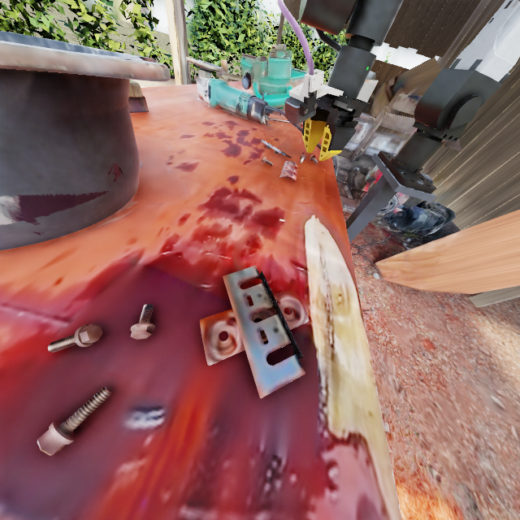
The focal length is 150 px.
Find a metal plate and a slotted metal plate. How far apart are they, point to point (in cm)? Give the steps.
Metal plate: pixel (210, 335), depth ≈ 10.2 cm
Slotted metal plate: pixel (254, 344), depth ≈ 9.7 cm
Offset in the image plane ≈ 3.0 cm
Depth offset = 10.2 − 9.7 = 0.5 cm
Straight-line distance = √(offset in the image plane² + depth offset²) = √(3.0² + 0.5²) = 3.0 cm
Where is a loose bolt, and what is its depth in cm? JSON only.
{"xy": [145, 331], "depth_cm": 9.1}
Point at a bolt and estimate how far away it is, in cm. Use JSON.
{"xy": [88, 331], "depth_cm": 8.6}
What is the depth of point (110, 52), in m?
0.145
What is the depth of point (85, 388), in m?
0.081
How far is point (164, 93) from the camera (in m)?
0.487
